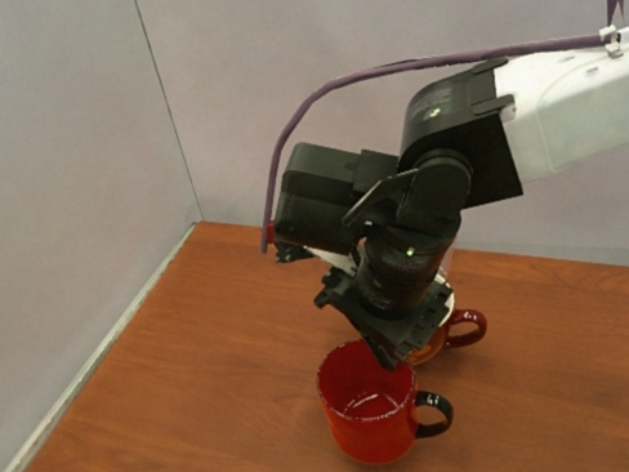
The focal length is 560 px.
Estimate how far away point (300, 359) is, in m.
0.677
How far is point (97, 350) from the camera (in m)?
0.782
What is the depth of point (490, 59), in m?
0.344
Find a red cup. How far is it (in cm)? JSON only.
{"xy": [351, 390], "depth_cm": 57.9}
